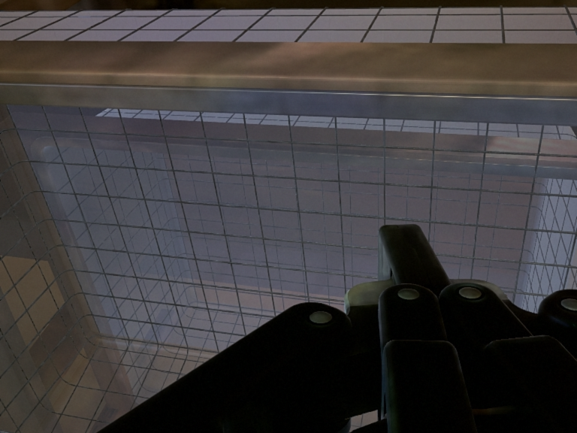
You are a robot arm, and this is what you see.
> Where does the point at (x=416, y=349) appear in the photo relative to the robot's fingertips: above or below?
The point at (x=416, y=349) appears below the robot's fingertips in the photo.
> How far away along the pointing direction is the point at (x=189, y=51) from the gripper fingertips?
11.4 centimeters forward.
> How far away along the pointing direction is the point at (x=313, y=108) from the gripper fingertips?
7.8 centimeters forward.
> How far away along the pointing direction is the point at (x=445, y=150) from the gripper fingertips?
26.4 centimeters forward.
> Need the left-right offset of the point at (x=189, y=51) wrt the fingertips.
From here, 7.0 centimeters to the left.
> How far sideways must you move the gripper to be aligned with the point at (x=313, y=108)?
It's 2.0 centimeters to the left.
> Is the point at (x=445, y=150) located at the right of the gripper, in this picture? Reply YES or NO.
YES
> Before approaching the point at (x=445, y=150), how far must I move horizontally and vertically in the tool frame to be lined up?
Go 8.4 centimeters to the right and 4.6 centimeters down.
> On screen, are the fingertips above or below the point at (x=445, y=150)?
In the frame, the fingertips are below the point at (x=445, y=150).
